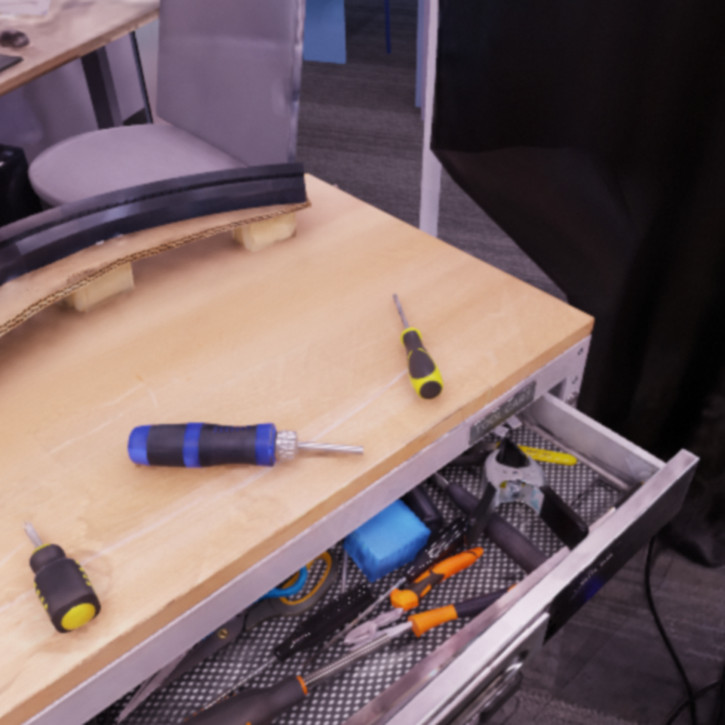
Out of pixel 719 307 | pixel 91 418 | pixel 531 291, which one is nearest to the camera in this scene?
pixel 91 418

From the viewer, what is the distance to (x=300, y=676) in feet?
1.847

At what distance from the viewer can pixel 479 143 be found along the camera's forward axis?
1.222 metres

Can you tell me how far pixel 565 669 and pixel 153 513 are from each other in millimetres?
1080

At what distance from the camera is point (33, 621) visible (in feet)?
1.622

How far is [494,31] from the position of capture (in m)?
1.071

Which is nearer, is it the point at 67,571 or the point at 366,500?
the point at 67,571

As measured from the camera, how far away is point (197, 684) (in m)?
0.582

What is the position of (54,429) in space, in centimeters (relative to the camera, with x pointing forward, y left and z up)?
(63.9, 25.9, -5.6)

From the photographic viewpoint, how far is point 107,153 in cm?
204.8

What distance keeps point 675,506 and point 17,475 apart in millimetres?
576

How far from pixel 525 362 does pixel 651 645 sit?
987mm

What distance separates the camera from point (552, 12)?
1.071 meters

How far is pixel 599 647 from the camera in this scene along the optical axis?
1417mm

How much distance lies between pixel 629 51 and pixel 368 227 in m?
0.511

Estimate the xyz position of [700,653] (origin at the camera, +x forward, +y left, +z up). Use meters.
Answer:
(1.403, -0.639, -0.549)

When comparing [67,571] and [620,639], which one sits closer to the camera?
[67,571]
